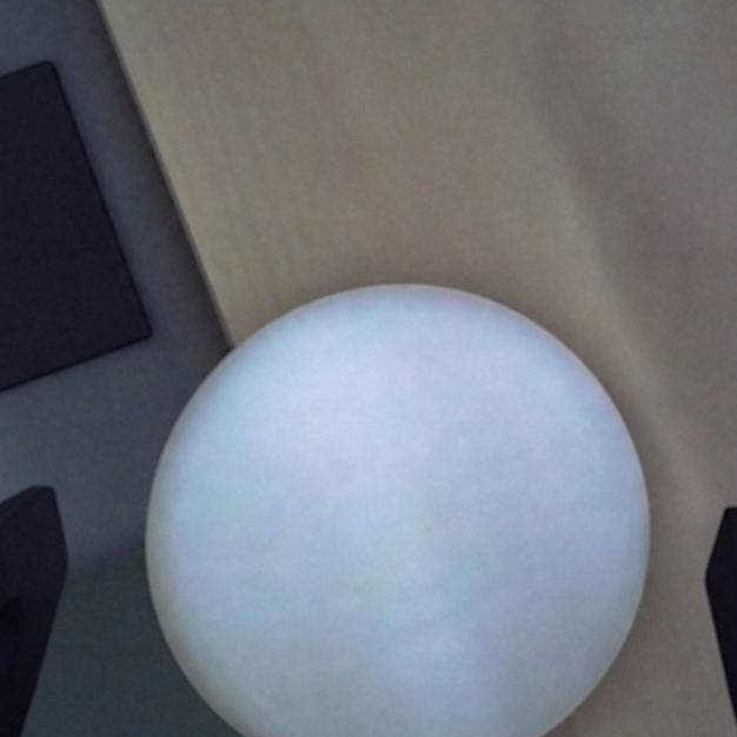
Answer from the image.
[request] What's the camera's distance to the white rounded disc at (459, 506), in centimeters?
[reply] 10.4 cm
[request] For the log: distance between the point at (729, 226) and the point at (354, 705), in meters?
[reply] 0.096 m
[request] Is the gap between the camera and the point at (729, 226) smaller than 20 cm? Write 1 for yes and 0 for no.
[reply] 1
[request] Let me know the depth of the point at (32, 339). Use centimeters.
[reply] 58.1 cm
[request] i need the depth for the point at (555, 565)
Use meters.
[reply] 0.104 m
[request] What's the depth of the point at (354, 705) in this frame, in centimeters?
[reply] 10.5 cm
